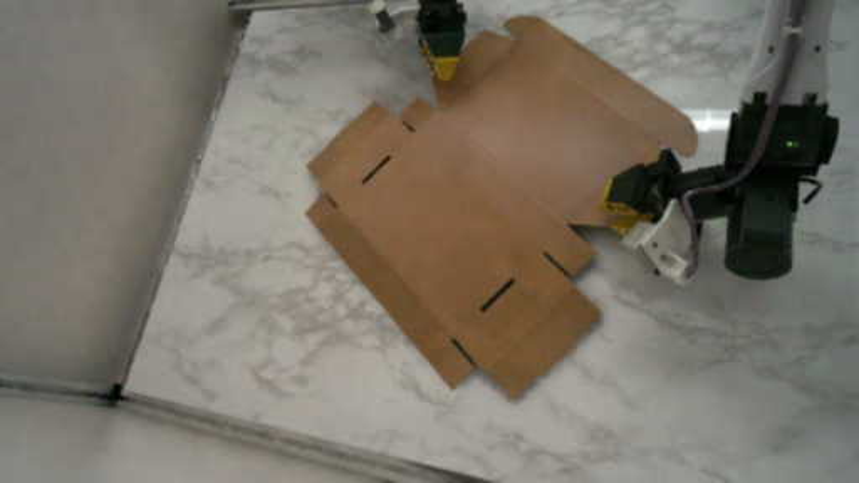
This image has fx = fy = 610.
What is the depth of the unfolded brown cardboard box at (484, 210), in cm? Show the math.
Actual size ≈ 46.2 cm
Opposite edges: (385, 310), (623, 72)
Apparent size = √((623 - 385)² + (310 - 72)²) = 337 px
Depth = focal length × actual size / apparent size = 610 × 46.2 / 337 = 83.6 cm
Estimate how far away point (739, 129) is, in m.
0.550
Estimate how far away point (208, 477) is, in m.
0.538
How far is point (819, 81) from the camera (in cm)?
50.8
